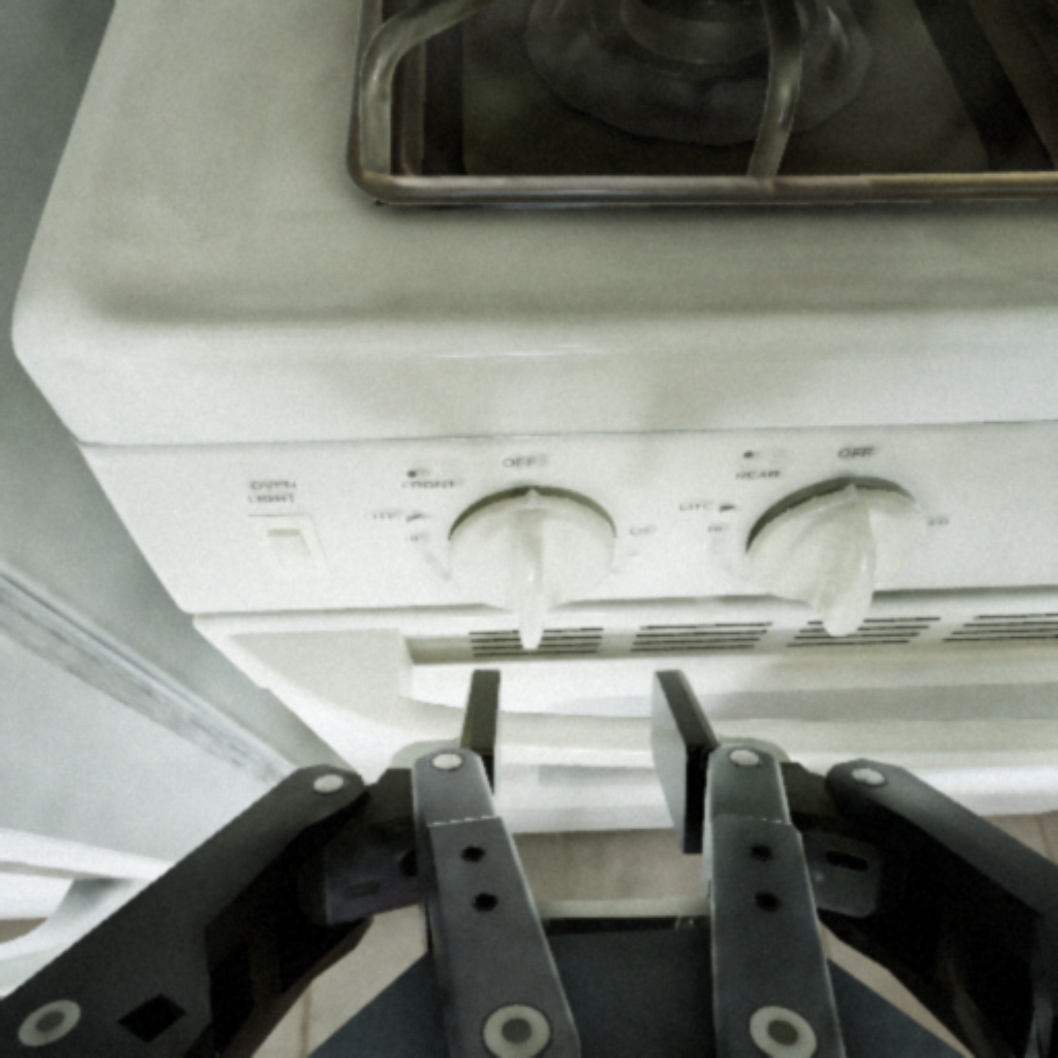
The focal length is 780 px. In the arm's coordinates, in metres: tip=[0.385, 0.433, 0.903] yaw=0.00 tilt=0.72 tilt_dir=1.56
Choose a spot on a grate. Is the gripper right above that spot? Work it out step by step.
Grate: at (424, 17)
Going straight down, the gripper lands at: (531, 887)
Gap right in the image ≈ -0.036 m
Gap up in the image ≈ 0.145 m
Image right, in the arm's axes = (cos(yaw), sin(yaw)) = (cos(0.00), sin(0.00)) = (1.000, 0.000)
Image up, in the arm's axes = (-sin(yaw), cos(yaw)) = (0.000, 1.000)
Move = gap right * image right + gap up * image up = -0.036 * (1.000, 0.000) + 0.145 * (0.000, 1.000) = (-0.036, 0.145) m
New position = tip + move = (0.385, 0.433) + (-0.036, 0.145) = (0.349, 0.578) m
Length of the move = sqrt((-0.036)^2 + 0.145^2) = 0.149 m
Lined up (within 0.02 m)? 0.149 >= 0.02, so no
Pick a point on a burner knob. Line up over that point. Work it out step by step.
Burner knob: at (519, 569)
Going straight down, the gripper lands at: (531, 887)
Gap right in the image ≈ -0.013 m
Gap up in the image ≈ 0.041 m
Image right, in the arm's axes = (cos(yaw), sin(yaw)) = (cos(0.00), sin(0.00)) = (1.000, 0.000)
Image up, in the arm's axes = (-sin(yaw), cos(yaw)) = (0.000, 1.000)
Move = gap right * image right + gap up * image up = -0.013 * (1.000, 0.000) + 0.041 * (0.000, 1.000) = (-0.013, 0.041) m
New position = tip + move = (0.385, 0.433) + (-0.013, 0.041) = (0.372, 0.474) m
Length of the move = sqrt((-0.013)^2 + 0.041^2) = 0.043 m
Lined up to begin with (within 0.02 m)? 0.043 >= 0.02, so no
